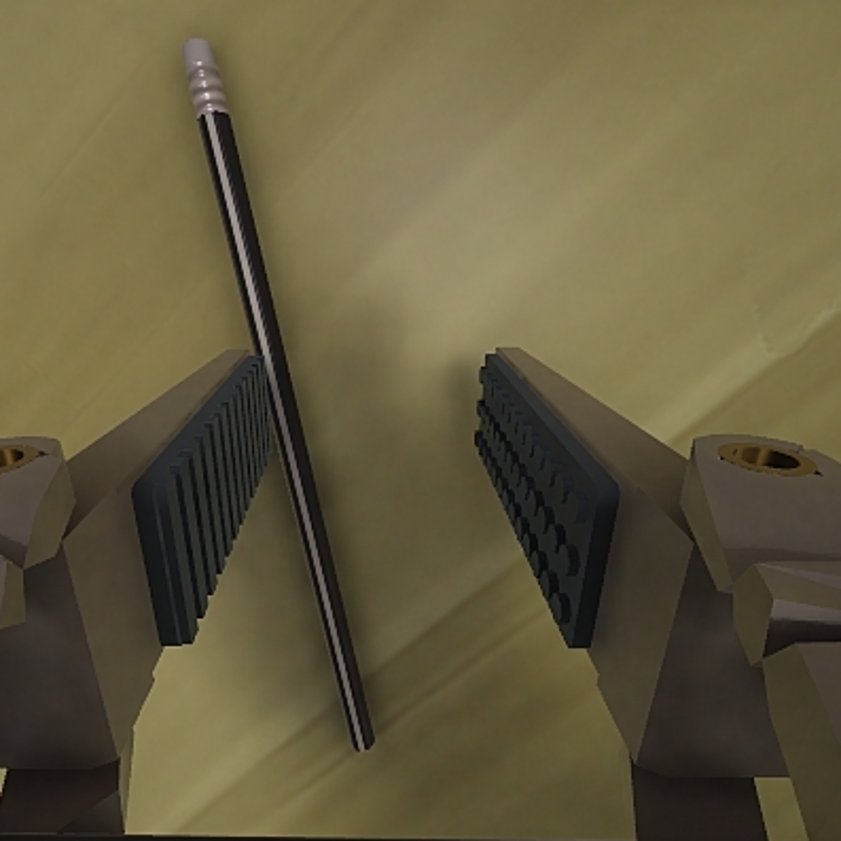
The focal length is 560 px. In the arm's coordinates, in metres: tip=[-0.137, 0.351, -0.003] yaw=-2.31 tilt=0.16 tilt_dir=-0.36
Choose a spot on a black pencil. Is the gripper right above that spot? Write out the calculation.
Black pencil: pixel (303, 507)
Where the gripper would land: (381, 378)
Gap right in the picture: about -0.020 m
Gap up in the picture: about -0.033 m
Picture right, in the arm's axes = (cos(yaw), sin(yaw)) = (cos(-2.31), sin(-2.31)) = (-0.674, -0.739)
Picture up, in the arm's axes = (-sin(yaw), cos(yaw)) = (0.739, -0.674)
Move = gap right * picture right + gap up * picture up = -0.020 * (-0.674, -0.739) + (-0.033) * (0.739, -0.674) = (-0.011, 0.037) m
Target = tip + move = (-0.137, 0.351) + (-0.011, 0.037) = (-0.148, 0.388) m
Distance to move = sqrt((-0.011)^2 + 0.037^2) = 0.039 m
Lined up (within 0.02 m)? 0.039 >= 0.02, so no
